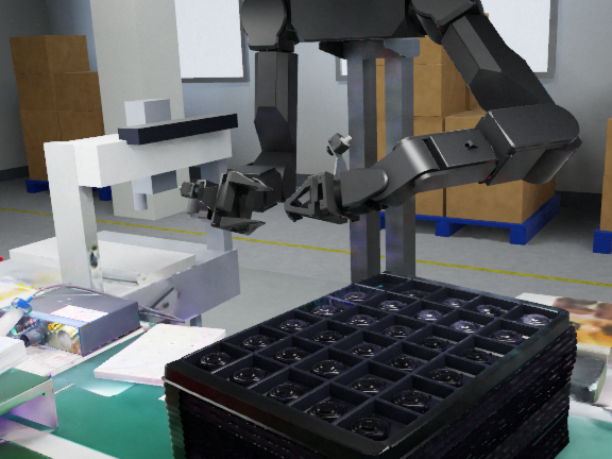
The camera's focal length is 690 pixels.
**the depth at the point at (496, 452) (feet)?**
approximately 2.7 ft

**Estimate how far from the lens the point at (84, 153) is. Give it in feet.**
approximately 5.2 ft

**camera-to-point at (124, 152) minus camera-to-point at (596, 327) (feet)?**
approximately 1.2 ft

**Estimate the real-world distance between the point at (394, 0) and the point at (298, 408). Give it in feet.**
approximately 2.9 ft

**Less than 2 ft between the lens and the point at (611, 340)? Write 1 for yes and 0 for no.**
0

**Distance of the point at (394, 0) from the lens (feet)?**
approximately 4.4 ft

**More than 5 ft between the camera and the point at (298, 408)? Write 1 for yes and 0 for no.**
0

